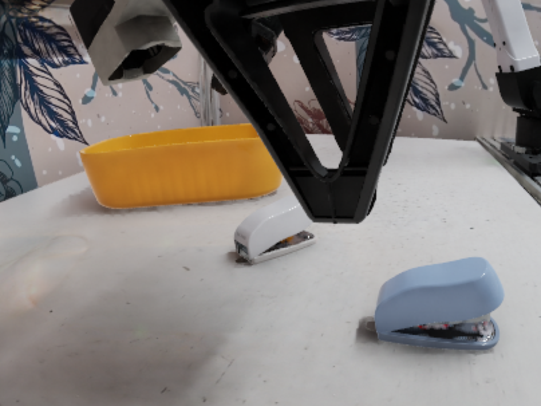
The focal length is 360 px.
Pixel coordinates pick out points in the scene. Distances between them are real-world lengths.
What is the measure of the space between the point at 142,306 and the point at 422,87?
2.622 feet

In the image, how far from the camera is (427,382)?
124 millimetres

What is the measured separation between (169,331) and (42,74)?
589 mm

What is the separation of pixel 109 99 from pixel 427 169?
638mm

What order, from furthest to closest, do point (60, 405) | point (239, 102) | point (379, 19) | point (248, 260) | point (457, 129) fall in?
point (457, 129) > point (248, 260) > point (60, 405) > point (239, 102) > point (379, 19)

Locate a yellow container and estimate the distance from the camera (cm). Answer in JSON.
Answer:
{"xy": [147, 168], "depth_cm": 34.9}

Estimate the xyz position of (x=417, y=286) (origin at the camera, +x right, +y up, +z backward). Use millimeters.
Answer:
(62, -36, -141)

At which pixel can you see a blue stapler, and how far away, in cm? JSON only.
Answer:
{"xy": [466, 294], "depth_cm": 13.1}

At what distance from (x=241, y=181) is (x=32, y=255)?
0.22 m

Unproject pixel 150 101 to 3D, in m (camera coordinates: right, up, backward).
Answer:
(-0.296, 0.243, -0.819)

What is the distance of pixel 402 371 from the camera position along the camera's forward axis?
0.13 m

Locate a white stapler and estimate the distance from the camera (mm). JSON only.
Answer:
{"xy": [281, 217], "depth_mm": 244}

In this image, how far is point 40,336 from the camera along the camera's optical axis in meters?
0.17

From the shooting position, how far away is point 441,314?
0.451 ft

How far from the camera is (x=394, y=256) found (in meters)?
0.23

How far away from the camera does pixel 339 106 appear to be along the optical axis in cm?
13.9

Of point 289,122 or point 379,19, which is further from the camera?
point 289,122

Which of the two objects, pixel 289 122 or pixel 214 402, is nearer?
pixel 289 122

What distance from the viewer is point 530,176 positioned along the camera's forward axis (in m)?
0.41

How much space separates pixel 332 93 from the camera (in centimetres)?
13.9
